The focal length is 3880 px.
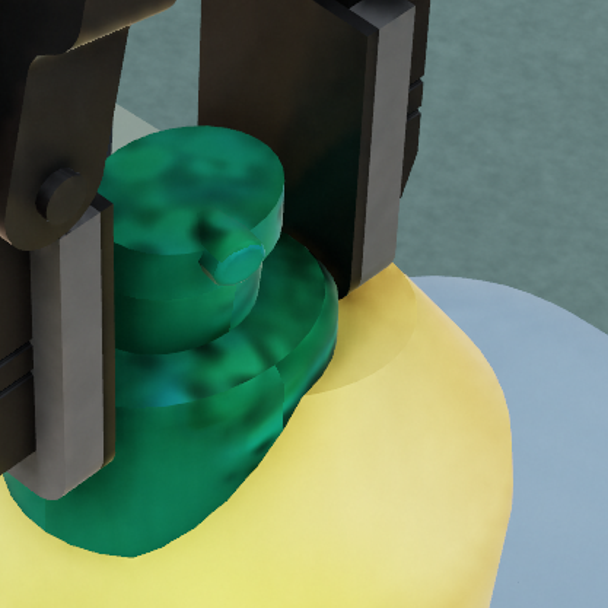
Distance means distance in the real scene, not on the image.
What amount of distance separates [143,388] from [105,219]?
0.100 feet

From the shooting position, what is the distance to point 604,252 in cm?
196.7

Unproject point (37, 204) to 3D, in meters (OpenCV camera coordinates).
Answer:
(-0.023, -0.009, 0.336)

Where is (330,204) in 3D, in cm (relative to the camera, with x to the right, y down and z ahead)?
(0.3, -1.0, 38.4)

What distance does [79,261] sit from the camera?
349 mm

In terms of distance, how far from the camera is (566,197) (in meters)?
2.00

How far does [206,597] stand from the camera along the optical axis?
1.261 feet

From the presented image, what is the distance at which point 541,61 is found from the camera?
207.4cm

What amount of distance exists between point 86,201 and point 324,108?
4.1 cm

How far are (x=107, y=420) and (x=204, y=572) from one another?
25 mm

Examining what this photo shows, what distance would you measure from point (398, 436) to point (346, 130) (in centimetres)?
3.3

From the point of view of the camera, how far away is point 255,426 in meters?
0.38

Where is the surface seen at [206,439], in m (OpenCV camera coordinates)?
(-0.009, 0.013, 0.376)

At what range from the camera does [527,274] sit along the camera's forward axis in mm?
1952

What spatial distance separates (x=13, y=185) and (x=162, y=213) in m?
0.04

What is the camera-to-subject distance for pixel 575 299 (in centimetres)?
194.1

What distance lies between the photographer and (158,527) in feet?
1.26
